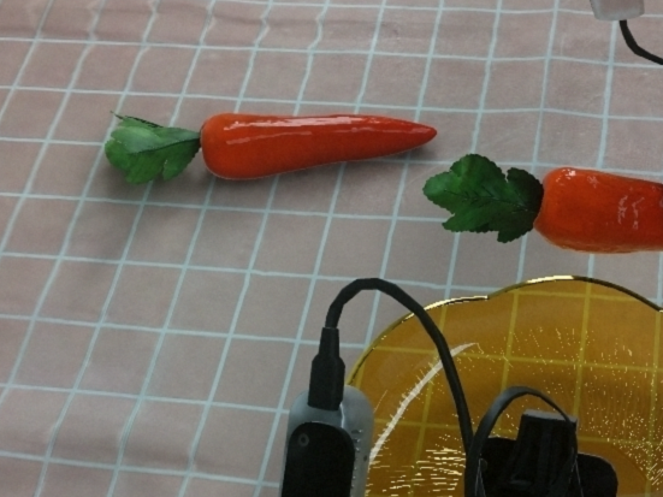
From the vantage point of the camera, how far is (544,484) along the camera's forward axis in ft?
1.790

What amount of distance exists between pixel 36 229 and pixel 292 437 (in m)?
0.442

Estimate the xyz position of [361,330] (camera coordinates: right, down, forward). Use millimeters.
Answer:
(17, 46, 853)

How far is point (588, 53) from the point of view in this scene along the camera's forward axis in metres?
0.975

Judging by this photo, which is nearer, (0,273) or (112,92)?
(0,273)

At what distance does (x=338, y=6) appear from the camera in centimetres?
103.7

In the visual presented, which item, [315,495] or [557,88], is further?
[557,88]

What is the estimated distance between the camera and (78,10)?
106.3cm

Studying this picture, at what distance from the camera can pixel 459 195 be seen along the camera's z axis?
696 millimetres

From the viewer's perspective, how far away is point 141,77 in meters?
1.014

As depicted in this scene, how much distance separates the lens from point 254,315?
34.23 inches

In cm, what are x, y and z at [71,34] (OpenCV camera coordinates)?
(-17.8, -14.7, 105.0)

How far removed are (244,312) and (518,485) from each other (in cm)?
34.9

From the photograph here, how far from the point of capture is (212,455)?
807mm

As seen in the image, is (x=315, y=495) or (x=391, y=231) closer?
(x=315, y=495)

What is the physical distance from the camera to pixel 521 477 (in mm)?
551

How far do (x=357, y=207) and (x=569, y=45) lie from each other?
0.186 m

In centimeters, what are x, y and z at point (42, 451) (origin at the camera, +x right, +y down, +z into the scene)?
(-15.5, 10.9, 82.0)

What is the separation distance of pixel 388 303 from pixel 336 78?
7.60 inches

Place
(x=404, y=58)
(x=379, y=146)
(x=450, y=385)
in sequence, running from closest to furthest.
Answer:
(x=450, y=385) < (x=379, y=146) < (x=404, y=58)

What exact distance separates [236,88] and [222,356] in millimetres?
219

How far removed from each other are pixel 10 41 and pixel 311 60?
0.704ft

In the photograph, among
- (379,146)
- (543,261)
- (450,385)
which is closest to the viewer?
(450,385)
